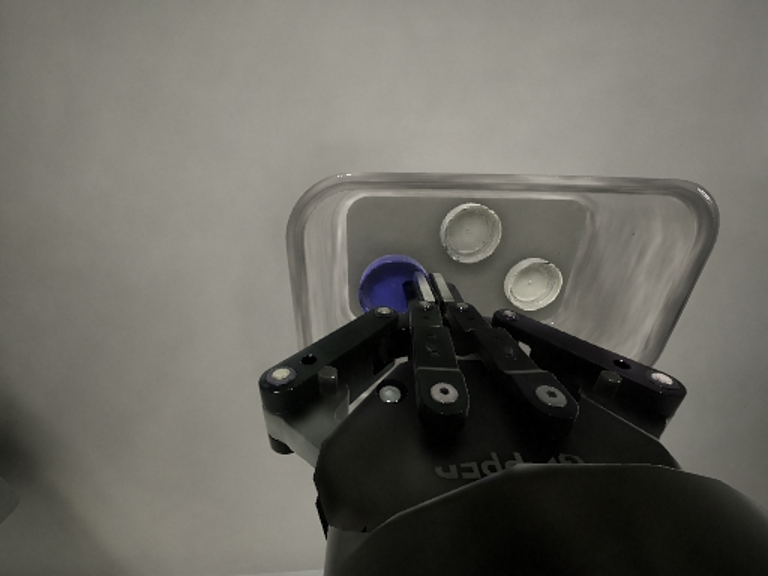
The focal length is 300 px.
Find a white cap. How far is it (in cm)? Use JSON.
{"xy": [537, 293], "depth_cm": 18.8}
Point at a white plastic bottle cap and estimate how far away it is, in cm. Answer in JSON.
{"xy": [470, 237], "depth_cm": 17.1}
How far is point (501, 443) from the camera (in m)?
0.068
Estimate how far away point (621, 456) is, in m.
0.066
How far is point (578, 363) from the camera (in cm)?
9.8
